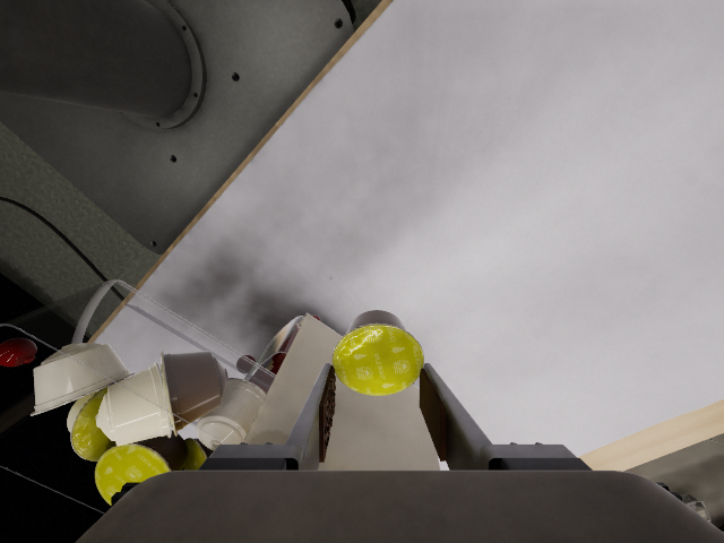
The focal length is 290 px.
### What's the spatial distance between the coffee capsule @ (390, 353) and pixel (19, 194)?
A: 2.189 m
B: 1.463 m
B

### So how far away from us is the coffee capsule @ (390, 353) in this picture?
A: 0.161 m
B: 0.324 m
A

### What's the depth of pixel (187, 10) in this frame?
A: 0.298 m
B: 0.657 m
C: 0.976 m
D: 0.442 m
D

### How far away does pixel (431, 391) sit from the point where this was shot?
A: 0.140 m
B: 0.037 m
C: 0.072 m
A

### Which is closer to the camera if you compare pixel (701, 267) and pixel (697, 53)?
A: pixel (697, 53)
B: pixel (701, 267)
A

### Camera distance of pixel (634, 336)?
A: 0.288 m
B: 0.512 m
A

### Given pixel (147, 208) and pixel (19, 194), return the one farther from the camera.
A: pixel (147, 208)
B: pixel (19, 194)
B

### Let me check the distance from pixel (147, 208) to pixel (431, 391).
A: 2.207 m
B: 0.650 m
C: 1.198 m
B

